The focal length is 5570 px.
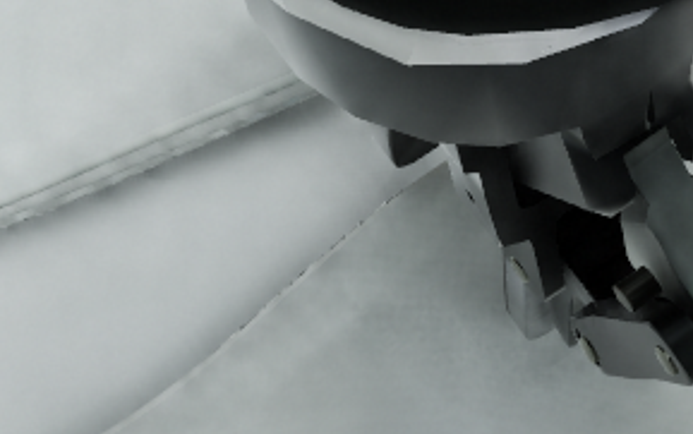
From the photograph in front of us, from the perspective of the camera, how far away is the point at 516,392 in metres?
0.894

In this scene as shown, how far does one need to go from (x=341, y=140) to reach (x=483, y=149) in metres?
0.118

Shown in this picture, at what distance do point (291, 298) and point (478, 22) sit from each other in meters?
0.212

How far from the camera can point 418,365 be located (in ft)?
2.941

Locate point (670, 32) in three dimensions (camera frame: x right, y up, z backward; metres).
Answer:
(0.044, 0.025, -0.751)

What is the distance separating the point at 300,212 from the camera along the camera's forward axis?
911 mm

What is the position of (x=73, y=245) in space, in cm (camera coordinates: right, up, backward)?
(-4.5, -0.5, -91.1)

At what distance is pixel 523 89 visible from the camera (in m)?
0.744

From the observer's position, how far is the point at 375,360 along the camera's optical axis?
2.944ft

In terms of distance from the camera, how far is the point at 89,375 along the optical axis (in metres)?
0.904

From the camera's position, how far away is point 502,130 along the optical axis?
0.757 m

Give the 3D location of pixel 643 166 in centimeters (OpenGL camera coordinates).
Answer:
(4.2, 0.7, -78.3)

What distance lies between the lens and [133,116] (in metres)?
0.912

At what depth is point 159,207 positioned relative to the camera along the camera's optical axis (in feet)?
2.994
